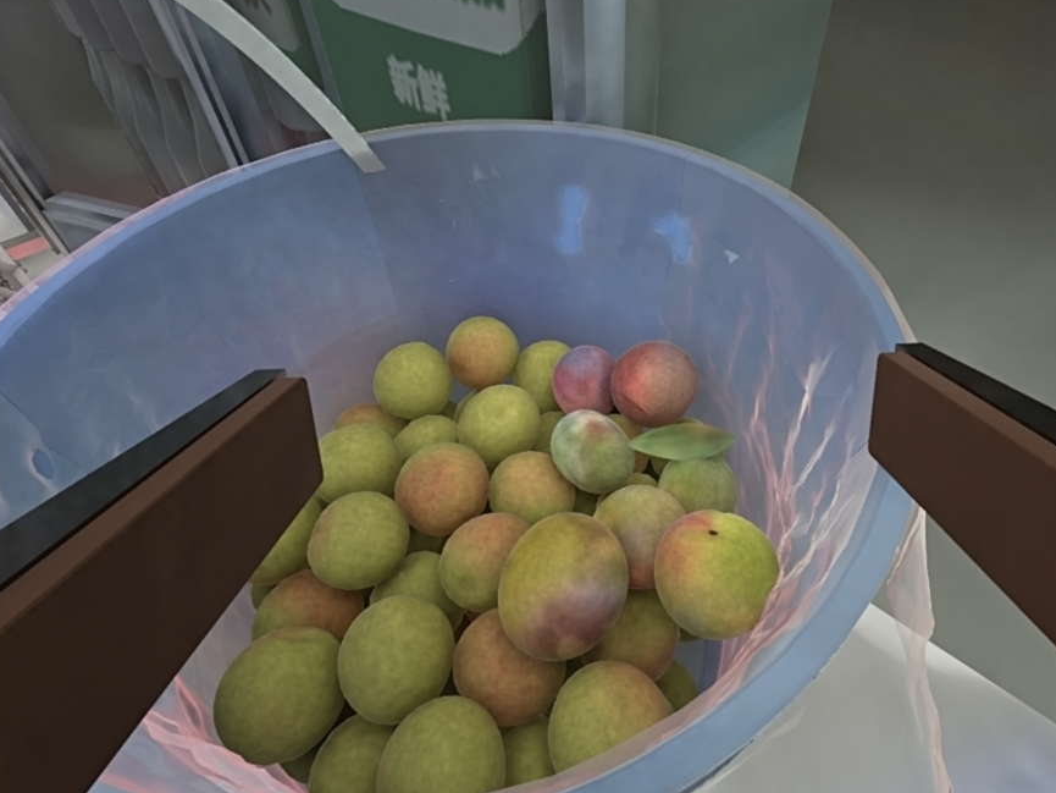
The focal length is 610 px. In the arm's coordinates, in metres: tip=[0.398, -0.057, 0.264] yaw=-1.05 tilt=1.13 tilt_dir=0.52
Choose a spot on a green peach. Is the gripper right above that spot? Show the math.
Green peach: at (734, 566)
Spot straight below the gripper: (605, 785)
Offset right in the picture ≈ 0.052 m
Offset up in the picture ≈ 0.055 m
Picture right, in the arm's axes = (cos(yaw), sin(yaw)) = (cos(-1.05), sin(-1.05)) = (0.498, -0.867)
Picture up, in the arm's axes = (-sin(yaw), cos(yaw)) = (0.867, 0.498)
Move = offset right × picture right + offset up × picture up = 0.052 × (0.498, -0.867) + 0.055 × (0.867, 0.498) = (0.074, -0.018) m
Target = tip + move = (0.398, -0.057) + (0.074, -0.018) = (0.472, -0.075) m
Length of the move = √(0.074² + (-0.018)²) = 0.076 m
Lined up (within 0.02 m)? 0.076 ≥ 0.02, so no
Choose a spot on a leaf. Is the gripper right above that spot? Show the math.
Leaf: at (714, 441)
Spot straight below the gripper: (605, 785)
Offset right in the picture ≈ 0.064 m
Offset up in the picture ≈ 0.135 m
Picture right, in the arm's axes = (cos(yaw), sin(yaw)) = (cos(-1.05), sin(-1.05)) = (0.498, -0.867)
Picture up, in the arm's axes = (-sin(yaw), cos(yaw)) = (0.867, 0.498)
Move = offset right × picture right + offset up × picture up = 0.064 × (0.498, -0.867) + 0.135 × (0.867, 0.498) = (0.149, 0.012) m
Target = tip + move = (0.398, -0.057) + (0.149, 0.012) = (0.547, -0.045) m
Length of the move = √(0.149² + 0.012²) = 0.149 m
Lined up (within 0.02 m)? 0.149 ≥ 0.02, so no
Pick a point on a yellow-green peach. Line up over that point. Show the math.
Yellow-green peach: at (565, 557)
Spot straight below the gripper: (605, 785)
Offset right in the picture ≈ -0.012 m
Offset up in the picture ≈ 0.064 m
Picture right, in the arm's axes = (cos(yaw), sin(yaw)) = (cos(-1.05), sin(-1.05)) = (0.498, -0.867)
Picture up, in the arm's axes = (-sin(yaw), cos(yaw)) = (0.867, 0.498)
Move = offset right × picture right + offset up × picture up = -0.012 × (0.498, -0.867) + 0.064 × (0.867, 0.498) = (0.050, 0.042) m
Target = tip + move = (0.398, -0.057) + (0.050, 0.042) = (0.448, -0.015) m
Length of the move = √(0.050² + 0.042²) = 0.065 m
Lined up before the move (within 0.02 m)? 0.065 ≥ 0.02, so no
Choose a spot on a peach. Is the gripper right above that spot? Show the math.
Peach: at (441, 471)
Spot straight below the gripper: (605, 785)
Offset right in the picture ≈ -0.075 m
Offset up in the picture ≈ 0.133 m
Picture right, in the arm's axes = (cos(yaw), sin(yaw)) = (cos(-1.05), sin(-1.05)) = (0.498, -0.867)
Picture up, in the arm's axes = (-sin(yaw), cos(yaw)) = (0.867, 0.498)
Move = offset right × picture right + offset up × picture up = -0.075 × (0.498, -0.867) + 0.133 × (0.867, 0.498) = (0.078, 0.131) m
Target = tip + move = (0.398, -0.057) + (0.078, 0.131) = (0.476, 0.074) m
Length of the move = √(0.078² + 0.131²) = 0.152 m
Lined up (within 0.02 m)? 0.152 ≥ 0.02, so no
